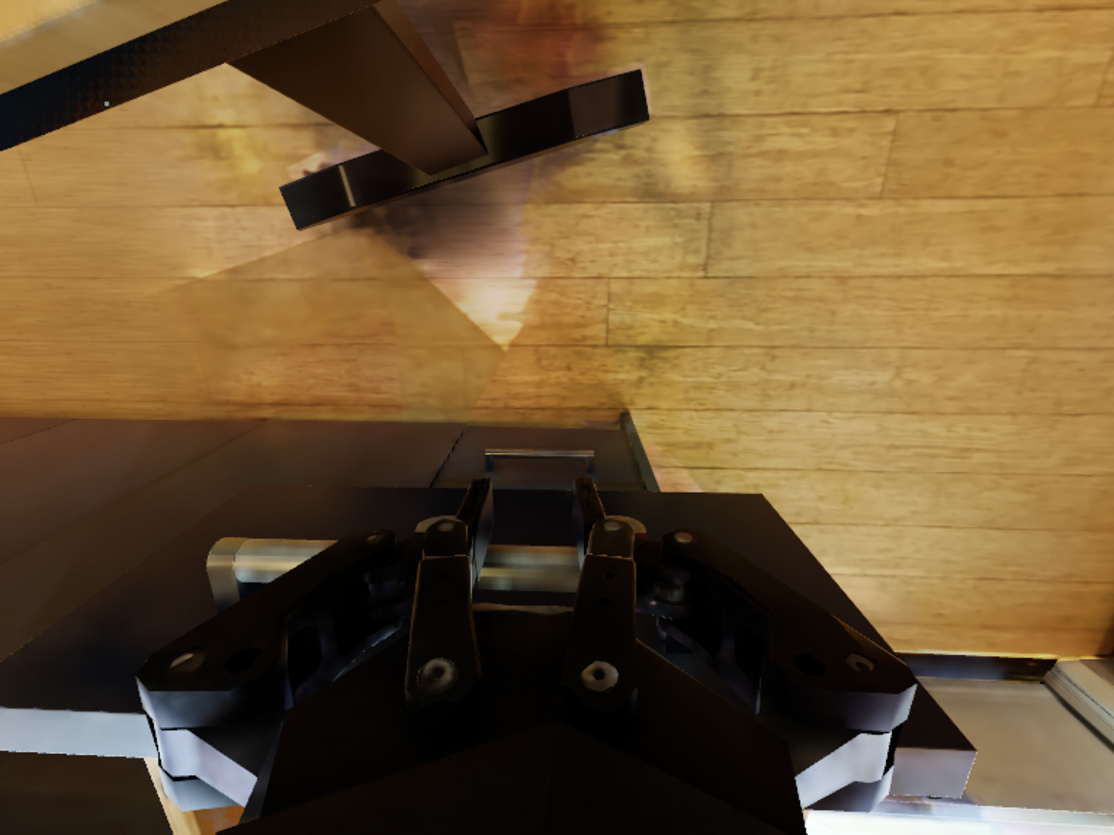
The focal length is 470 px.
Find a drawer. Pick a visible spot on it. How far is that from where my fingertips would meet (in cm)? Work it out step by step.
Where the fingertips would meet: pixel (531, 499), depth ~ 17.6 cm
Drawer: pixel (519, 455), depth ~ 72.9 cm
Ahead = object depth - fingertip depth = 72.9 - 17.6 = 55.3 cm
Right of the fingertips ~ -2.8 cm
Down from the fingertips ~ 2.9 cm
Straight-line distance = sqrt(ahead**2 + right**2 + down**2) = sqrt(55.3**2 + (-2.8)**2 + 2.9**2) = 55.4 cm
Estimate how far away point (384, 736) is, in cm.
7.1
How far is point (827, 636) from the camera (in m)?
0.088
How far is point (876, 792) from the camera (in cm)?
8.1
